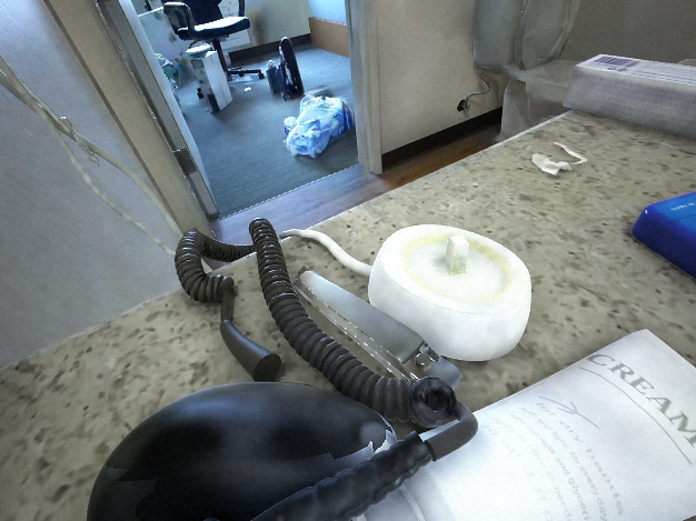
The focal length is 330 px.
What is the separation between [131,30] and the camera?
1125 millimetres

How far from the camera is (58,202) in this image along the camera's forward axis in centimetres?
33.2

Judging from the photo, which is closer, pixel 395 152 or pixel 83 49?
pixel 83 49

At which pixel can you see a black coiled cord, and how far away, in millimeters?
(378, 399), 96 millimeters

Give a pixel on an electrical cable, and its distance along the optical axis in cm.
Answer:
(49,122), 19.2 cm

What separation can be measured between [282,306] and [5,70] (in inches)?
7.78

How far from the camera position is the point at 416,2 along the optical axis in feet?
4.645

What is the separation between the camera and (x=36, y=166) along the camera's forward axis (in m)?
0.324

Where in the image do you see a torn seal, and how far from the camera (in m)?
(548,167), 0.197 m

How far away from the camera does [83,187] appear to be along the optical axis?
437 mm

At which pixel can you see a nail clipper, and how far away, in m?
(390, 348), 0.111 m

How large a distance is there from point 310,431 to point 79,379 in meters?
0.112

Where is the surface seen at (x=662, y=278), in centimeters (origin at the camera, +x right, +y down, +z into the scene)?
(12.9, 0.7, 13.5)

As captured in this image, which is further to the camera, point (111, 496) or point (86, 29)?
point (86, 29)

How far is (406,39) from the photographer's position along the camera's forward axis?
148.7 centimetres

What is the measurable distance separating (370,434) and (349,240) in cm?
10.8

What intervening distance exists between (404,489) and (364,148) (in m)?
1.841

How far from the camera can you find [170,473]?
65mm

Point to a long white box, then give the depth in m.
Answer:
(632, 96), 0.218 m

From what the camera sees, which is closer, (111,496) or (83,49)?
(111,496)

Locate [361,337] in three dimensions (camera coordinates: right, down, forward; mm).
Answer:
(5, 28, 123)

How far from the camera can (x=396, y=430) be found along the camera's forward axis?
104 mm
